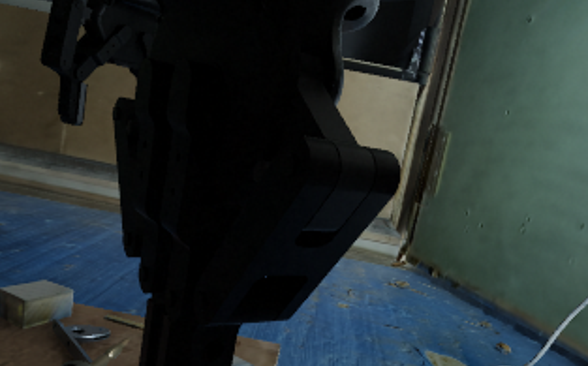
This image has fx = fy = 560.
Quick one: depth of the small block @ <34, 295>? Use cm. 40.2cm.
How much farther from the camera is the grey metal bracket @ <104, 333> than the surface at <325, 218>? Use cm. 28.0cm.
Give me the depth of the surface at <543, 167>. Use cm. 68.0cm.
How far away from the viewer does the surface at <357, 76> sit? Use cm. 100.0cm.
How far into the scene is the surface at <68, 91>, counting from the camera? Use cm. 49.7cm.
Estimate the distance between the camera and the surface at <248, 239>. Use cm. 12.3cm.
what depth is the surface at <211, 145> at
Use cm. 14.4cm.
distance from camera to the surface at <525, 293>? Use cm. 67.6cm.
